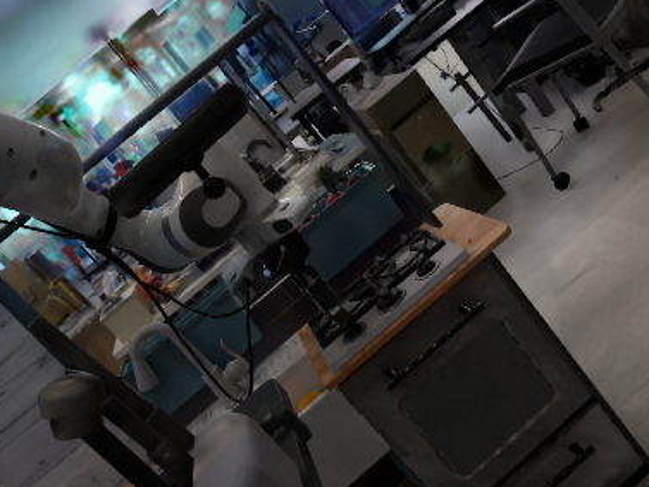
How far back from the lens is the oven door @ (x=467, y=386)? Answer in metres. Answer in JSON.
Answer: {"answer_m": 1.16}
Give me the direct distance from the oven door @ (x=467, y=386) to the spot at (x=555, y=24). Answer in metres. Answer in JSON.
Answer: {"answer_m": 1.70}
Can you tell how far the spot at (x=519, y=332) is from the camera? Answer in metres. Answer in JSON.
Answer: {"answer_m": 1.14}
What is the direct line distance between the spot at (x=519, y=332) and the spot at (x=396, y=401)? Answer in metres. Answer in JSON.
Answer: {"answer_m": 0.23}
With the spot at (x=417, y=432) as zero, what's the depth of the spot at (x=555, y=24)? Answer in metres. Answer in JSON.
Answer: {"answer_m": 1.26}
Who's closer to the camera, the spot at (x=207, y=272) or the spot at (x=396, y=401)? Answer in JSON.
Answer: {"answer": "spot at (x=396, y=401)"}
